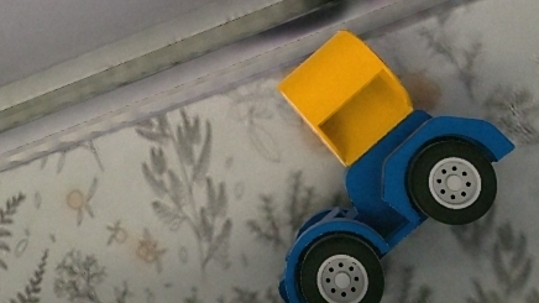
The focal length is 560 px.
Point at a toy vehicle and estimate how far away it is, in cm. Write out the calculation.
Position in the image: (456, 172)
Endpoints: (286, 302), (493, 123)
Size in pixels = √((493 − 286)² + (302 − 123)²) = 274 px
Actual size ≈ 8.9 cm
Depth = focal length × actual size / size in pixels = 560 × 8.9 / 274 = 18.2 cm
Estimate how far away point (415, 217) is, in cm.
18.3
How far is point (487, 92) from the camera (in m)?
0.240
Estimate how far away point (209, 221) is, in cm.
24.9
